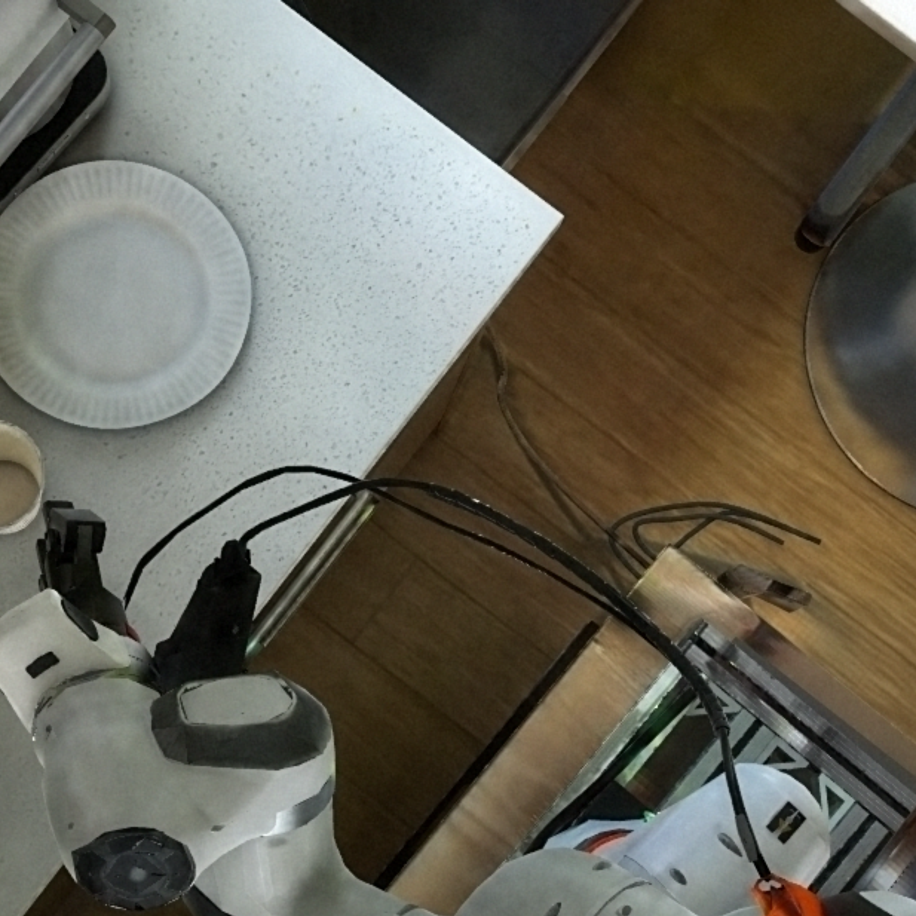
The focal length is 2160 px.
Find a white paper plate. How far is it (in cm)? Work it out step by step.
Position in the image: (91, 254)
Opposite edges: (112, 160), (112, 429)
Apparent size = 429 - 160 = 269 px
Actual size ≈ 22.6 cm
Distance = focal length * actual size / apparent size = 2160 * 22.6 / 269 = 181.5 cm
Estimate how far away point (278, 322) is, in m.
1.802
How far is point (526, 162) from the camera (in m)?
2.779
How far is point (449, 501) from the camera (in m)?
1.427
